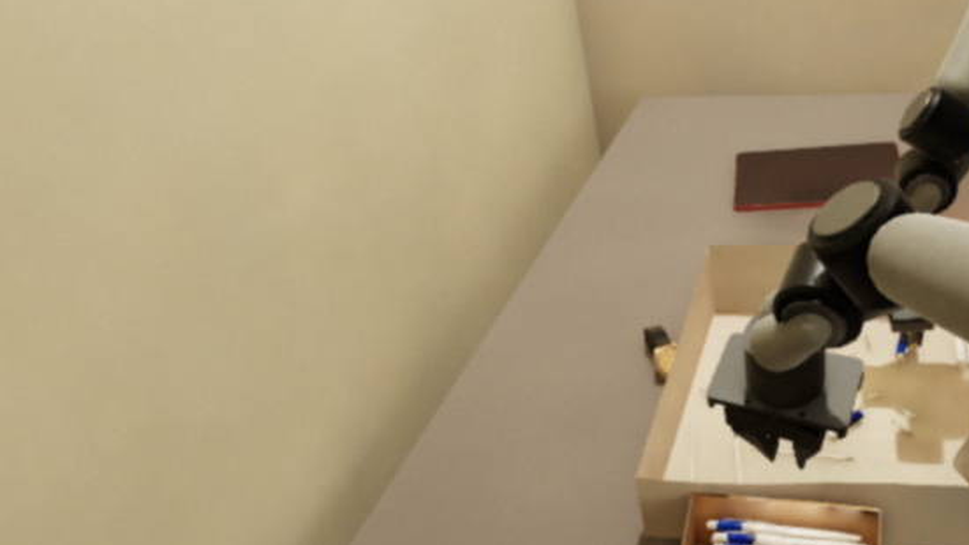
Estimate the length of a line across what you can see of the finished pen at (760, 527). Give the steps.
Real size ≈ 13.5 cm
Edge pixels: (706, 523), (856, 535)
Apparent size = sqrt((856 - 706)^2 + (535 - 523)^2) = 150 px
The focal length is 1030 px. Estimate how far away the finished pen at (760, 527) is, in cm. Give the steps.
Distance from the camera = focal length * real size / apparent size = 1030 * 13.5 / 150 = 92.7 cm
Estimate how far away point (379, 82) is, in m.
1.284
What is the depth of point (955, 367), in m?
1.157
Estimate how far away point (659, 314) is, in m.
1.341
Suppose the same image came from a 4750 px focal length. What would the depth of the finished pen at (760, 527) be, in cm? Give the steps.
Distance from the camera = focal length * real size / apparent size = 4750 * 13.5 / 150 = 427.5 cm
